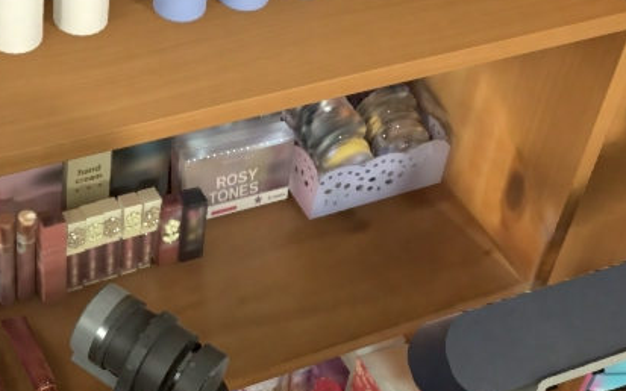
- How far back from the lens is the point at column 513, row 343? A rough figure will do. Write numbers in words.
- sixty-seven centimetres
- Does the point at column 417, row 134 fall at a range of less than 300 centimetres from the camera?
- yes
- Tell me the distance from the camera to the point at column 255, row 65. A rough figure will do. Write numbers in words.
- one hundred three centimetres
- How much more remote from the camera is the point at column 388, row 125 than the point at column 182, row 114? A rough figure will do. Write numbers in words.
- forty-seven centimetres
